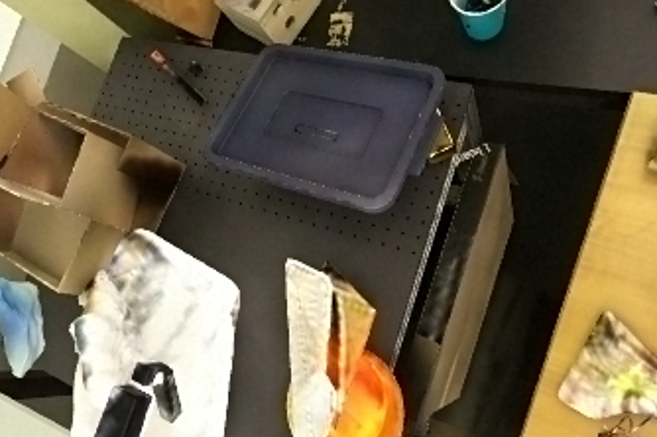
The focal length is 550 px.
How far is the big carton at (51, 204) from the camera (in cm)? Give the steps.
True size: about 29.8 cm
Endpoints: (21, 268), (92, 118)
Size in the image = sqrt((92 - 21)^2 + (268 - 118)^2) = 166 px
Distance = focal length * true size / size in the image = 550 * 29.8 / 166 = 98.7 cm
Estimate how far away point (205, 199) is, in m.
1.04
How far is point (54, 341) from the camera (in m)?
1.09
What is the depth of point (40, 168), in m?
0.92
